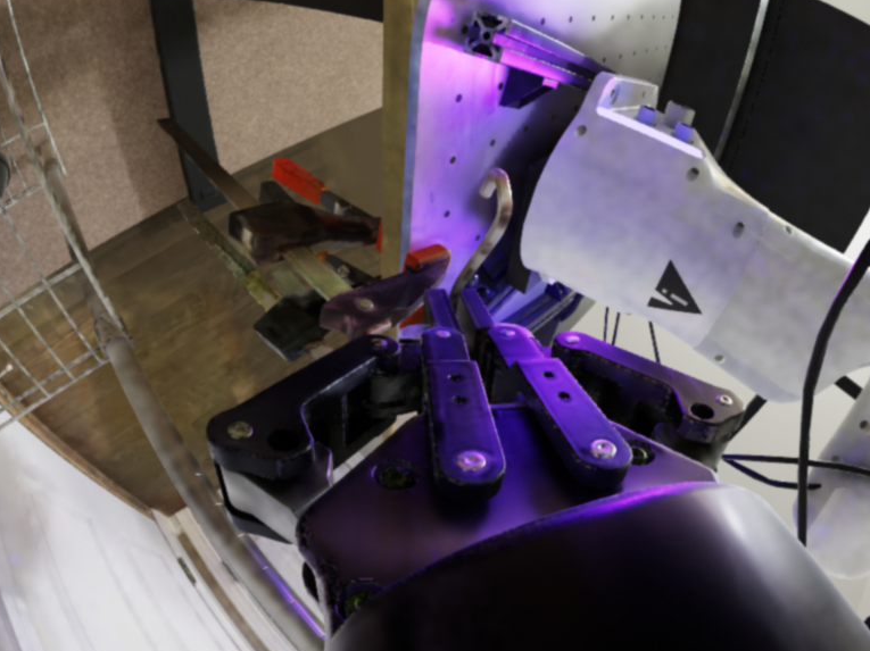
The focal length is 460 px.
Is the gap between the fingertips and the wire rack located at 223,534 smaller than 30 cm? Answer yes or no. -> yes
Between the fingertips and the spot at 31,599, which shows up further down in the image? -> the spot at 31,599
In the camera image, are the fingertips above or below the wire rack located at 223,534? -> above
